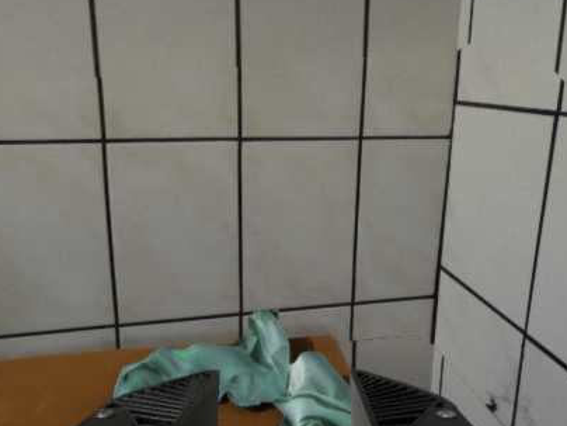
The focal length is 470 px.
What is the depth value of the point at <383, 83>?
81.2 cm
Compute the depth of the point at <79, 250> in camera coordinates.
80.5 cm
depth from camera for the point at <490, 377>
78.8 cm
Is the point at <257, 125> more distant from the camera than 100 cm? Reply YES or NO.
NO
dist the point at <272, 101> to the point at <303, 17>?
14.7 cm
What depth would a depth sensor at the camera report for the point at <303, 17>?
75.9 cm
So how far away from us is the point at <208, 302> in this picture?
87.0 cm
